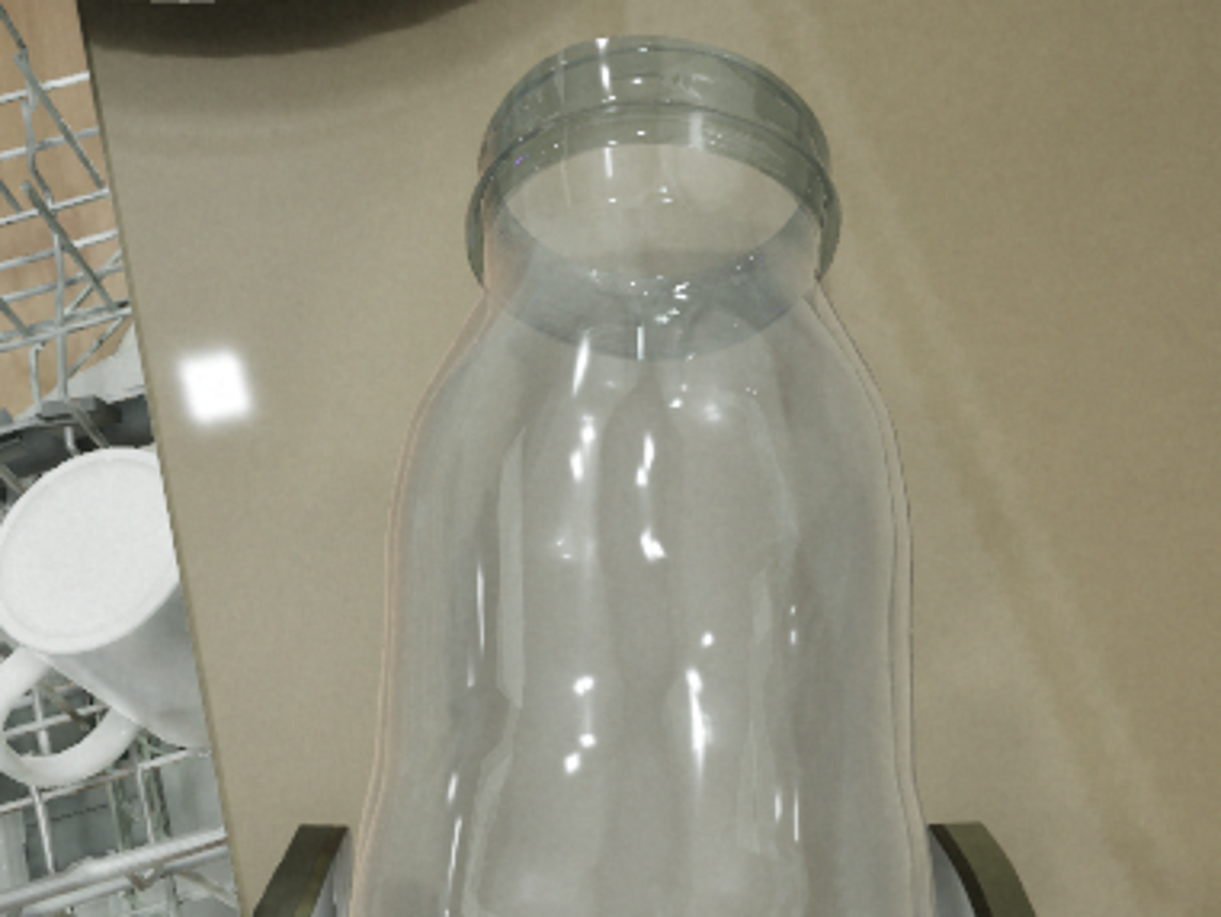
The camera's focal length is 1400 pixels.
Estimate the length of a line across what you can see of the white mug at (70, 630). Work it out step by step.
Physical size ≈ 11.6 cm
Endpoints: (43, 477), (96, 772)
Size in the image = sqrt((96 - 43)^2 + (772 - 477)^2) = 300 px
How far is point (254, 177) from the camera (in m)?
0.279
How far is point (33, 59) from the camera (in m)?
1.485
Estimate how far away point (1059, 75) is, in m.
0.282
